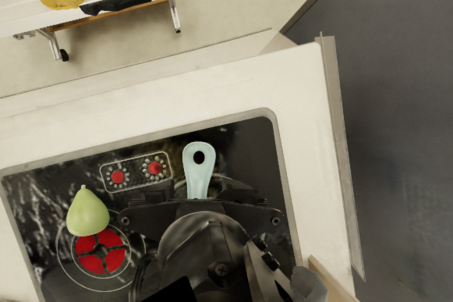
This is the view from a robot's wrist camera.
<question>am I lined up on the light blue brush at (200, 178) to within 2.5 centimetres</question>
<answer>Yes</answer>
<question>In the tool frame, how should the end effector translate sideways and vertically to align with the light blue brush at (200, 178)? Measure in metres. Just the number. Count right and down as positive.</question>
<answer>0.003, -0.011</answer>
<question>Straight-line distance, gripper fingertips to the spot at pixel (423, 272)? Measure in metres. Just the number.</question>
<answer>0.367</answer>
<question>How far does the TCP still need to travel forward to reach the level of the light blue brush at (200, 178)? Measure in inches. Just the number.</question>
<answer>0.3</answer>
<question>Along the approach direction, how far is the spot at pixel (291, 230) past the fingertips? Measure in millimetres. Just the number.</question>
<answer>13</answer>
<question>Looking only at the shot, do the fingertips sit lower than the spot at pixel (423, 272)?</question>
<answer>No</answer>
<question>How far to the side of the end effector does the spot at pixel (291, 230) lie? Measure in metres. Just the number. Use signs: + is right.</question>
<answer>0.094</answer>
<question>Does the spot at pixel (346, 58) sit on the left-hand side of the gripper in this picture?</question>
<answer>No</answer>
